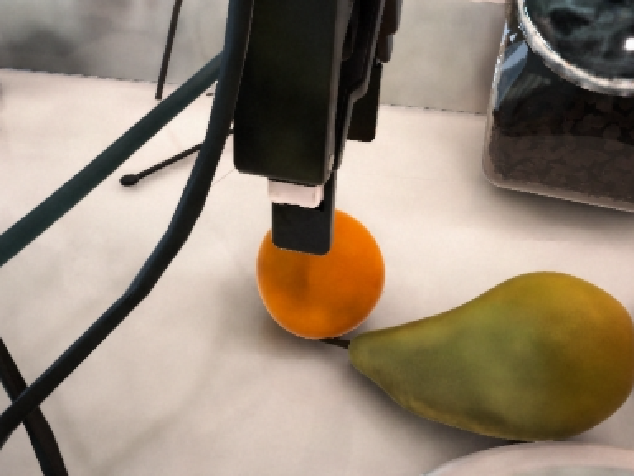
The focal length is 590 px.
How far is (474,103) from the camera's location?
1.901 feet

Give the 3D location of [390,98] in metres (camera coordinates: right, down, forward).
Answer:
(0.073, -0.139, 0.592)

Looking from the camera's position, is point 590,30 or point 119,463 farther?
point 590,30

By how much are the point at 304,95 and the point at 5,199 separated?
33.1 centimetres

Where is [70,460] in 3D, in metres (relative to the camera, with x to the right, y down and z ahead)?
(-0.098, 0.089, 0.232)

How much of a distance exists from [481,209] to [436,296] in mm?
114

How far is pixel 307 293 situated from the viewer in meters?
0.273

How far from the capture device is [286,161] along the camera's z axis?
16.4 centimetres

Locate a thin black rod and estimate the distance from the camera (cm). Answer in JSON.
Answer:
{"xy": [142, 174], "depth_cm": 43.6}

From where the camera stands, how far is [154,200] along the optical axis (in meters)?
0.412

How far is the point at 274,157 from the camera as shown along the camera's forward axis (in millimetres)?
165

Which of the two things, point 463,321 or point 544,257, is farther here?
point 544,257

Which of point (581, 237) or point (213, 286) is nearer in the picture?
point (213, 286)

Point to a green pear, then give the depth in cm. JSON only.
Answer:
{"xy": [486, 354], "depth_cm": 23.1}

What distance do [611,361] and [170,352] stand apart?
0.191m

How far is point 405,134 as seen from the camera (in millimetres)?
533

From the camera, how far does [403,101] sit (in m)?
0.591

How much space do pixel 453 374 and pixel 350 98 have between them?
11.9cm

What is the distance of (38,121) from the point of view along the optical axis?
0.526 meters
